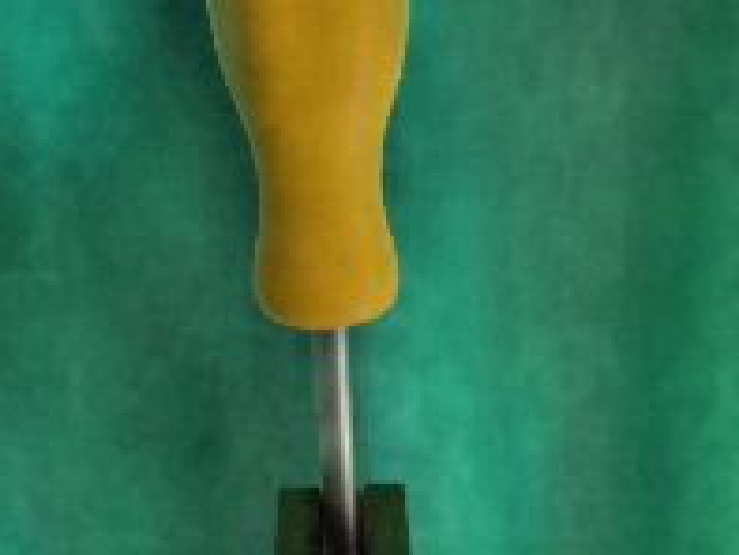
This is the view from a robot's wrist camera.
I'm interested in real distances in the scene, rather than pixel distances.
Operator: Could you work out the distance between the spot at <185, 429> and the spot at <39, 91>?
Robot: About 8.1 cm.
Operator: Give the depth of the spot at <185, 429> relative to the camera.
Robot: About 19.2 cm.
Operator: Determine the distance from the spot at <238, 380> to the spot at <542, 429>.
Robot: About 6.9 cm.
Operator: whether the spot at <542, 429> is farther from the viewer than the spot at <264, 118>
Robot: Yep.
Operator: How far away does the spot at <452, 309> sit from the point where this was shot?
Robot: About 17.5 cm.
